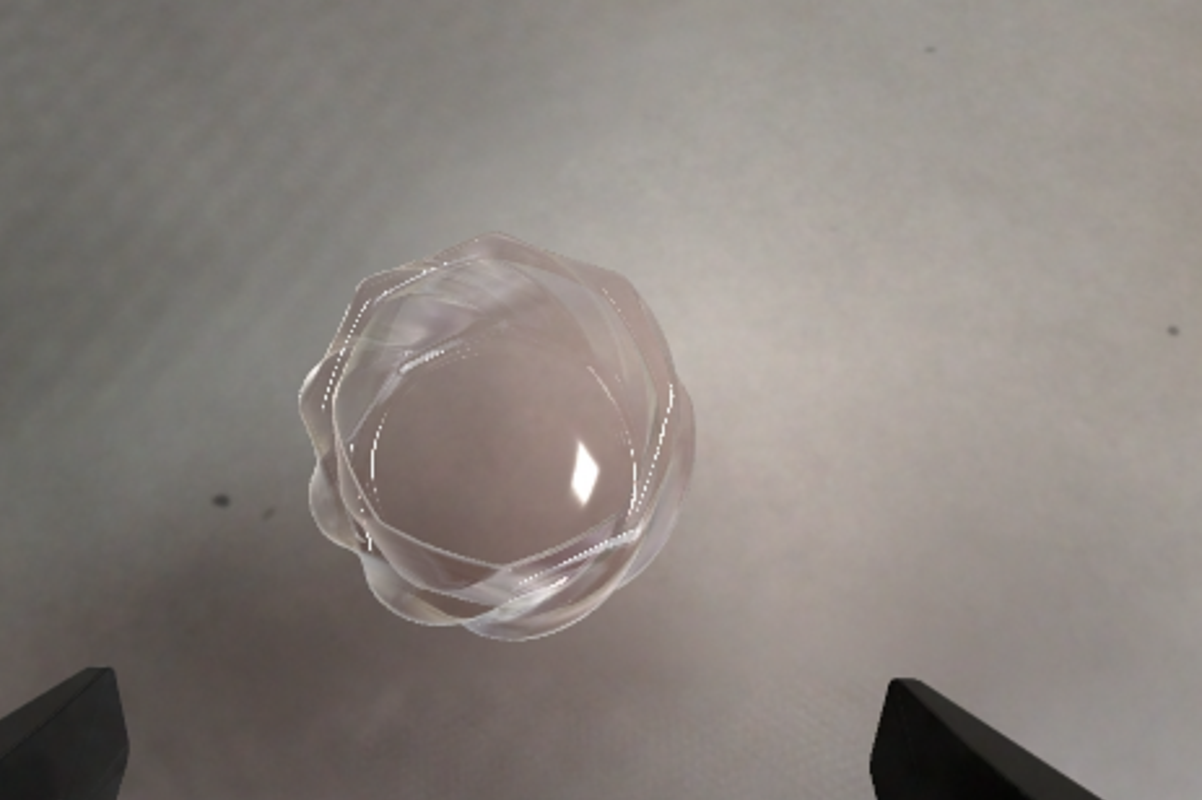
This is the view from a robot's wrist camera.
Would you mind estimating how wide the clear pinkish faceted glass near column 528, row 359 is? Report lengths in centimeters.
6.5 centimetres.
